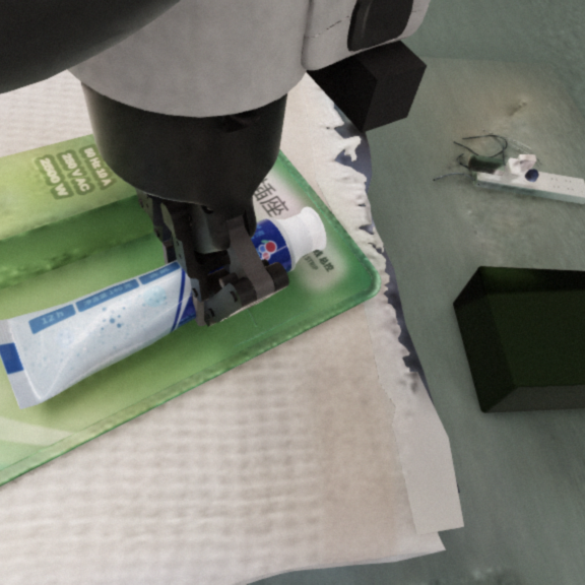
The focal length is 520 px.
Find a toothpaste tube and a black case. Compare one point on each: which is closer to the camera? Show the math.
Toothpaste tube: pixel (31, 369), depth ≈ 27.2 cm
Black case: pixel (569, 333), depth ≈ 109.0 cm
Compare the depths: 27.2 < 109.0
Answer: toothpaste tube
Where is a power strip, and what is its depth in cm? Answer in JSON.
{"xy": [530, 185], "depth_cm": 151.7}
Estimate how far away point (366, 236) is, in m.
0.395
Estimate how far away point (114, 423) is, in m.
0.287
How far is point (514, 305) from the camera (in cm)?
110.4
